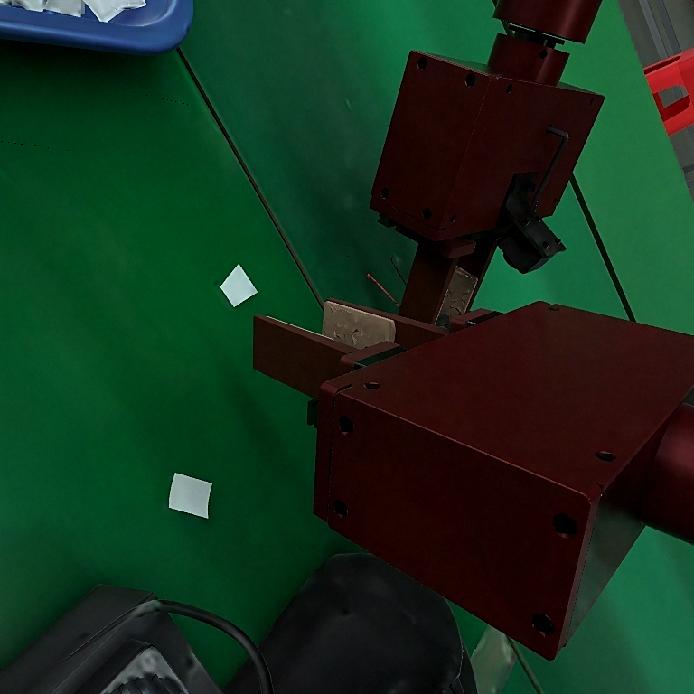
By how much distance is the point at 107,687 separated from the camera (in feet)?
0.556

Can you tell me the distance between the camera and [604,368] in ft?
0.609

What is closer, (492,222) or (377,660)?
(377,660)

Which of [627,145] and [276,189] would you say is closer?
[276,189]

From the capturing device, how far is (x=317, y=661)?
256mm

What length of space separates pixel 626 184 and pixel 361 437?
72.6cm

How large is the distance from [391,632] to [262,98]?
29.1cm

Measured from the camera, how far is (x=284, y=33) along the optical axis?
37.2 centimetres

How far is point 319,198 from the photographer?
365 mm

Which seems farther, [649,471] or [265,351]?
[265,351]

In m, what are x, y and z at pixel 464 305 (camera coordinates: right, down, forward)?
(0.074, -0.026, 0.377)

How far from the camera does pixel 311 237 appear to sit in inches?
13.94

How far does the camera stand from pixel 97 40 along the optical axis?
0.781ft

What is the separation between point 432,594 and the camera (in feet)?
0.939

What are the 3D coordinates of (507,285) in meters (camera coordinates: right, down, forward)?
(0.134, -0.052, 0.501)

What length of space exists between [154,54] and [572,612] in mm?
263

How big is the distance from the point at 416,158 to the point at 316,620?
0.216 meters

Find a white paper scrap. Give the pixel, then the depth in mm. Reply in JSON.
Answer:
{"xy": [240, 283], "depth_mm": 306}
